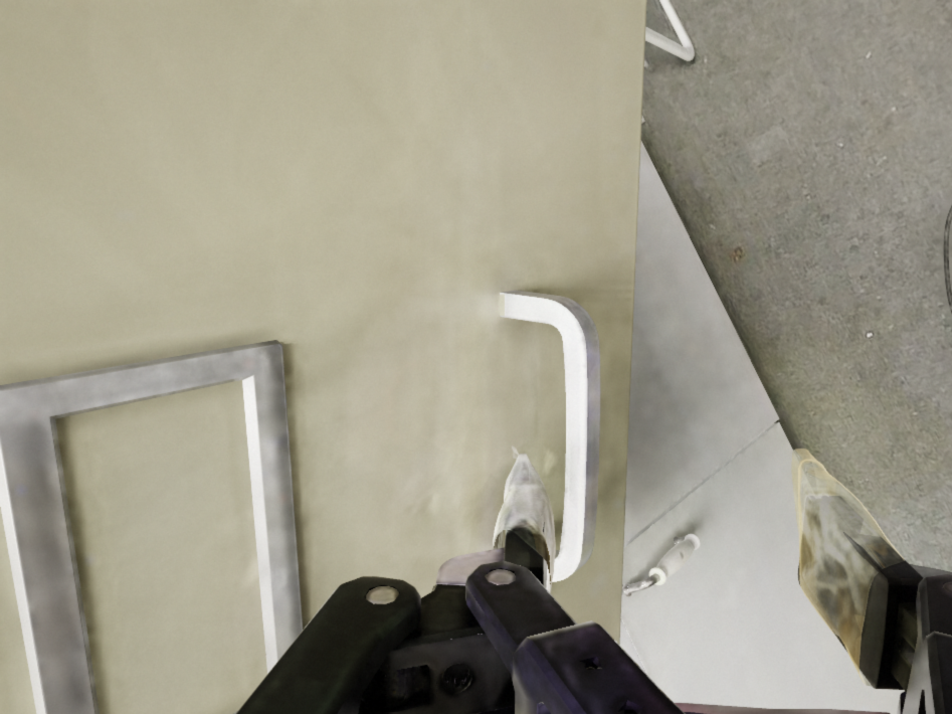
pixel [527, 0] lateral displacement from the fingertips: left 3 centimetres
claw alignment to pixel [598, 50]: left 1 centimetre / up 12 centimetres
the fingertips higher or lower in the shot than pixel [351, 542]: higher
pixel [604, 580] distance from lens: 32 centimetres
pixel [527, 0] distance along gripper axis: 6 centimetres
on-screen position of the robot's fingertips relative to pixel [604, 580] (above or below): above
